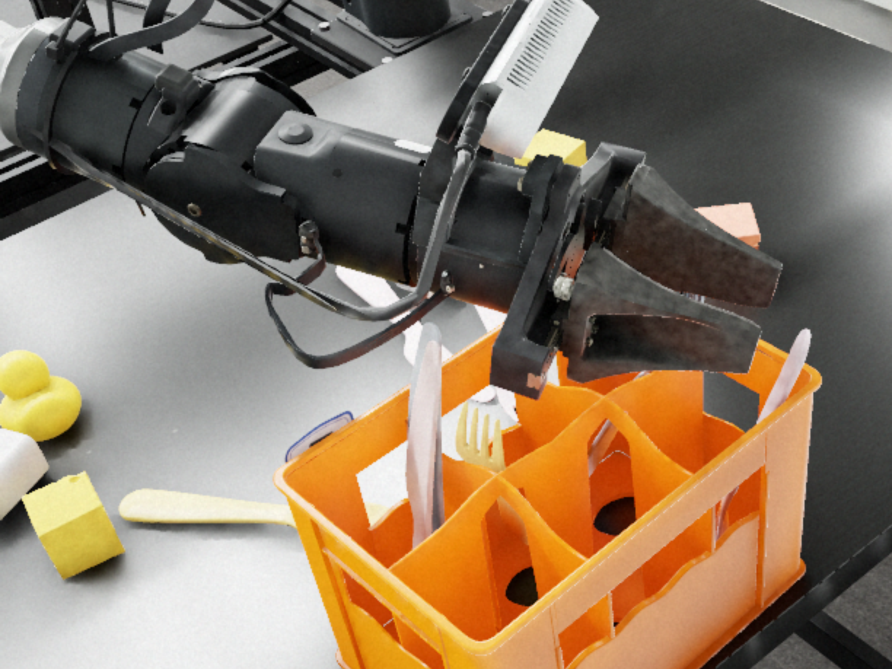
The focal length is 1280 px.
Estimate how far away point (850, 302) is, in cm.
76.9
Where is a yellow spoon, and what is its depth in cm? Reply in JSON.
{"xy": [166, 512], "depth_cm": 68.3}
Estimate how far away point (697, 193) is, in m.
0.86
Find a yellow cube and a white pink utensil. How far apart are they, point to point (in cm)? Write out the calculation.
Yellow cube: pixel (60, 515), depth ≈ 64.7 cm
White pink utensil: pixel (789, 369), depth ≈ 52.3 cm
Difference in the image plane ≈ 35.3 cm
Depth difference = 64.7 - 52.3 = 12.4 cm
Straight-line distance = sqrt(difference in the image plane^2 + depth difference^2) = sqrt(35.3^2 + 12.4^2) = 37.4 cm
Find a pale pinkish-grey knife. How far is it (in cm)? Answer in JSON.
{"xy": [423, 455], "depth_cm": 53.7}
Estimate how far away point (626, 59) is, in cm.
100.2
